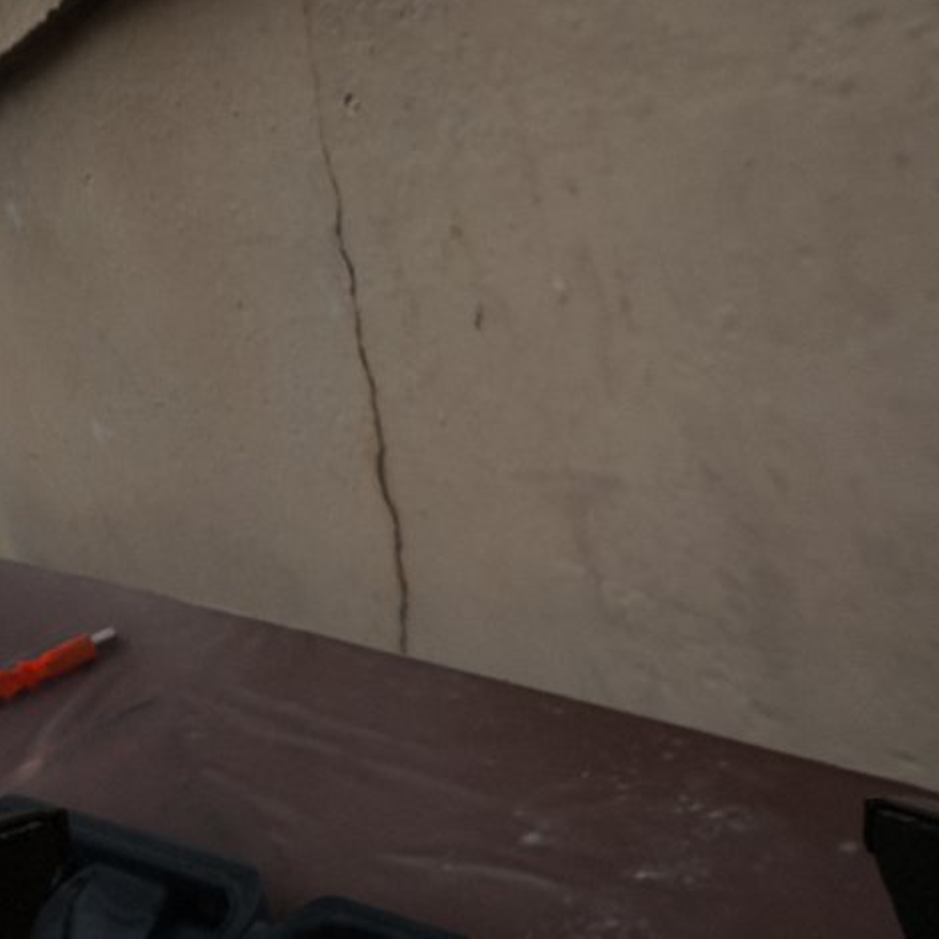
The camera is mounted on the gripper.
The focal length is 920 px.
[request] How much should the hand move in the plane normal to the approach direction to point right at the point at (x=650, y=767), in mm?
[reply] To line the gripper up with the point at (x=650, y=767) in its own frame, it should move 54 millimetres right and 110 millimetres down.
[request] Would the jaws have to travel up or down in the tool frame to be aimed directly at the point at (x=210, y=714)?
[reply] The gripper should go down.
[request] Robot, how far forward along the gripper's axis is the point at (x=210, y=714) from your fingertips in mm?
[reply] About 351 millimetres along the axis.
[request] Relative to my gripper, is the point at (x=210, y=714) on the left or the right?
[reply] The answer is left.
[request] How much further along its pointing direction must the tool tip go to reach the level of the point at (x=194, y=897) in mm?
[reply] 205 millimetres from the fingertips.
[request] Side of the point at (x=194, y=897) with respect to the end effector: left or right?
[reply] Left for the point at (x=194, y=897).
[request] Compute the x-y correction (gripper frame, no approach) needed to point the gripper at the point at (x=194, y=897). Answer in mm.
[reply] The gripper should go 107 millimetres left and 149 millimetres down.
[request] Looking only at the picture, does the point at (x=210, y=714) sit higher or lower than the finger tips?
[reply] In the picture, the point at (x=210, y=714) appears higher than the finger tips.
